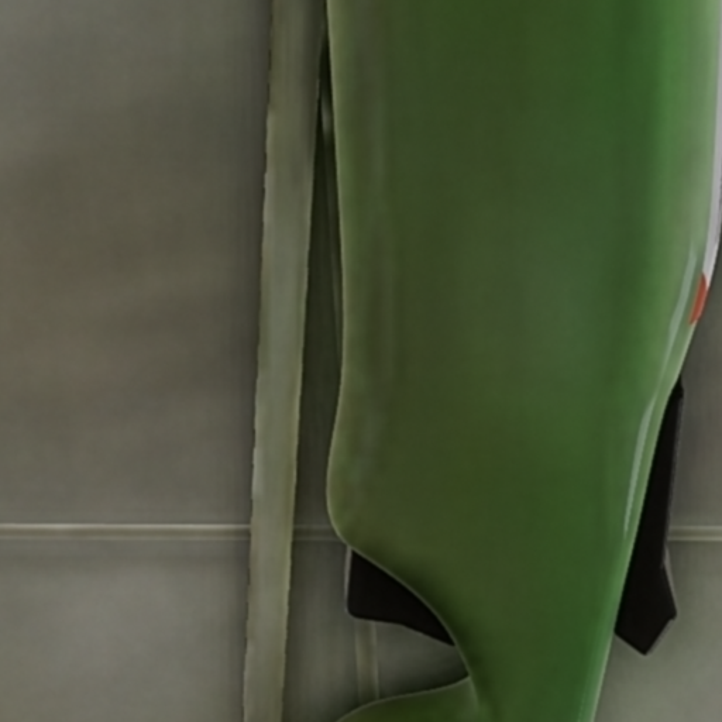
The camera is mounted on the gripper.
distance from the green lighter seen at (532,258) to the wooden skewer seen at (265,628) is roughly 3.0 inches
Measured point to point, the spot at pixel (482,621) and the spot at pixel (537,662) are 0.4 inches apart.
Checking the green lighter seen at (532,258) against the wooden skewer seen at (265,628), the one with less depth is the green lighter.
